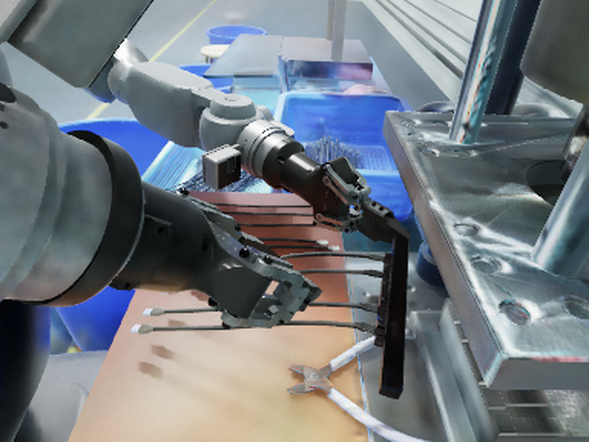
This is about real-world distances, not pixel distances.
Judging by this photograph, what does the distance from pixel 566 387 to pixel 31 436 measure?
87.7cm

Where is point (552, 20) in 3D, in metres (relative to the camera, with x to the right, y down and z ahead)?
(0.132, -0.102, 0.201)

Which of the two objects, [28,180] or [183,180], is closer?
[28,180]

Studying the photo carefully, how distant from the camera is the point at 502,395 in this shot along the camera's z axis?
0.34m

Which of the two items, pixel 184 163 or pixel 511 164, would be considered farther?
pixel 184 163

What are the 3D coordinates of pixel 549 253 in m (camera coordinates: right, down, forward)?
(0.123, 0.016, 0.190)

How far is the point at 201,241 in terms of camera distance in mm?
194

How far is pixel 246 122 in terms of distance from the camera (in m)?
0.54

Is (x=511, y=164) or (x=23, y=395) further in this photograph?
(x=23, y=395)

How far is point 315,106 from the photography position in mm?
1093

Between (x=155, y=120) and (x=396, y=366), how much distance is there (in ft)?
1.72

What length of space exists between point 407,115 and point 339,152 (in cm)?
70.1

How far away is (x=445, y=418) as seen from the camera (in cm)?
36.5

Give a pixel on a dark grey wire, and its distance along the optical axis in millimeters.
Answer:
[143, 327], 410 millimeters

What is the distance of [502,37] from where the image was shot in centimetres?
26.9

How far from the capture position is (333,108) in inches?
43.01

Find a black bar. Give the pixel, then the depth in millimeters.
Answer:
(391,378), 293 millimeters

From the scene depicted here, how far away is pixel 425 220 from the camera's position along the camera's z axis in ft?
0.81

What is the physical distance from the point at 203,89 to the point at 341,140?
1.970 ft
